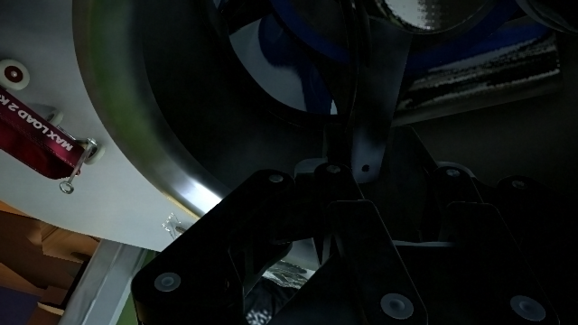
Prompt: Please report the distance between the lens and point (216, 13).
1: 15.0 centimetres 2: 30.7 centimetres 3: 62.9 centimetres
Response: 1

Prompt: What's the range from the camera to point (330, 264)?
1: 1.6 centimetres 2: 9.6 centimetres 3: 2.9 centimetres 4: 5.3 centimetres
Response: 2

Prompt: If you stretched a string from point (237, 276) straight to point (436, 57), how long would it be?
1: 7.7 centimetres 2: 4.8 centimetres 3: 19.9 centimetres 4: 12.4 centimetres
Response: 4

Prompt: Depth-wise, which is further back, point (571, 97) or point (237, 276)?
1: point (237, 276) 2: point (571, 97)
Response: 2

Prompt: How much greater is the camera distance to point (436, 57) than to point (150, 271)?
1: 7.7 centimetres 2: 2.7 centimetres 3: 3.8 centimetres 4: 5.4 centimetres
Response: 1

